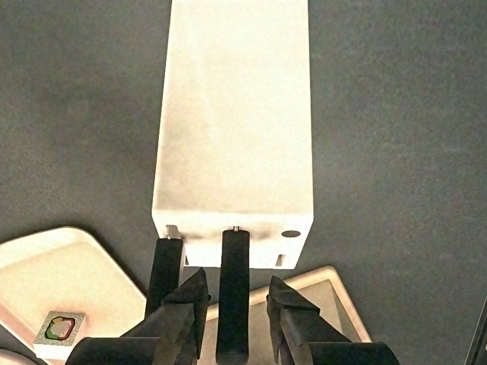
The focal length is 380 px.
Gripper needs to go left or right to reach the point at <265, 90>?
right

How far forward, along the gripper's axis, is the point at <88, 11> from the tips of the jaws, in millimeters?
roughly 112 mm

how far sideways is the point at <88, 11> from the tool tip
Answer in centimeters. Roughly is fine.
left 9 cm

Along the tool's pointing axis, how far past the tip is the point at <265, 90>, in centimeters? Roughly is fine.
roughly 4 cm

